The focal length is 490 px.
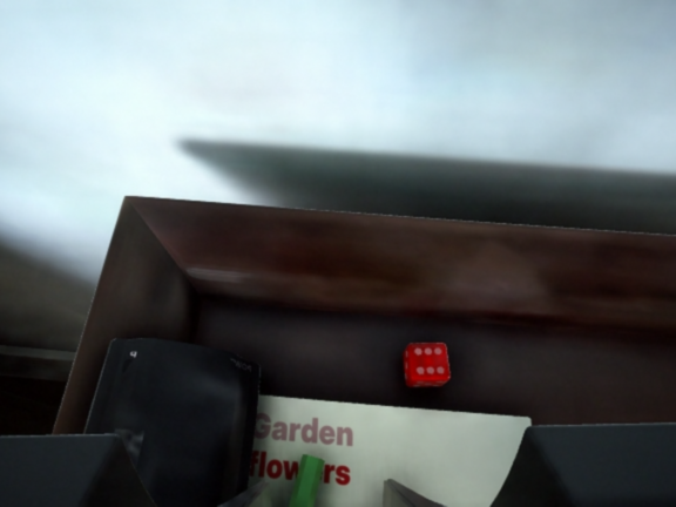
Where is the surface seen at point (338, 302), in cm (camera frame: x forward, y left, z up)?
(19.1, 0.0, -1.9)

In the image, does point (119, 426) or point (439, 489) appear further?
point (439, 489)

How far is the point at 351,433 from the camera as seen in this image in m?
0.17

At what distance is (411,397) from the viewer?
0.610 feet

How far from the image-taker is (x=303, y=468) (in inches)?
6.39

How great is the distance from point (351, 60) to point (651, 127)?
0.12 meters

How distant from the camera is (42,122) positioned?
0.21 meters

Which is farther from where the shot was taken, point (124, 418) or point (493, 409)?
point (493, 409)

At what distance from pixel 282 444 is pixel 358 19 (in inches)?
5.65

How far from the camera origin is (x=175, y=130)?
210mm

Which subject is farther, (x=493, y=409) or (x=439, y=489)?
(x=493, y=409)

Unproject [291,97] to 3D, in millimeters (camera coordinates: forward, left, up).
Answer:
(187, 18, 60)

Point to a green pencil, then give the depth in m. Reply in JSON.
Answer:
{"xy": [308, 473], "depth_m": 0.161}

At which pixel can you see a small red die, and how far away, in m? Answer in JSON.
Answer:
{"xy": [434, 370], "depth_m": 0.176}

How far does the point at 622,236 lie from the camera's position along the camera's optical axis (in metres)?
0.19

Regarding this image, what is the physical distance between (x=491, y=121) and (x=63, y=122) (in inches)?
7.09

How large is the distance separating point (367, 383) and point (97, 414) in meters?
0.09

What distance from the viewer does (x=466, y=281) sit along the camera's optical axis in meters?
0.19

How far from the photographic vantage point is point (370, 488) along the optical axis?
16.5 cm
